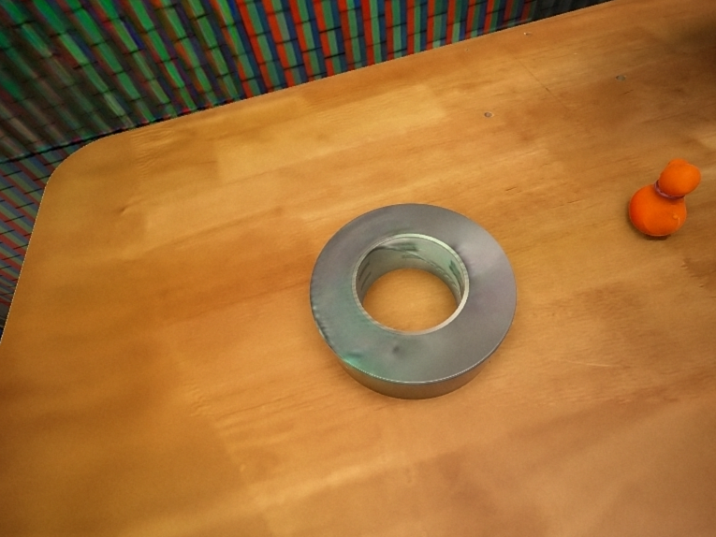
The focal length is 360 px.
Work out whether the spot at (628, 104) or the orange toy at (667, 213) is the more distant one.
The spot at (628, 104)
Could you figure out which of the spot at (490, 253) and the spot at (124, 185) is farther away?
The spot at (124, 185)
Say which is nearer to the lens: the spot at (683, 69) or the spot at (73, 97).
The spot at (683, 69)
